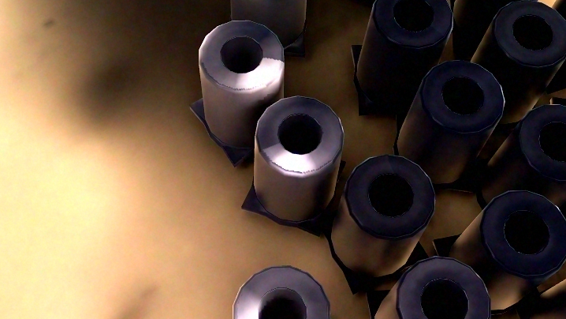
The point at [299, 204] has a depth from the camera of 17.4 cm.
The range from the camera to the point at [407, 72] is 18.1 cm.
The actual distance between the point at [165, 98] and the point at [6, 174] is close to 4.4 cm.
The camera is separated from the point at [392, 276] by 18.2 cm.
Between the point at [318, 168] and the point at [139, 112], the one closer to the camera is the point at [318, 168].
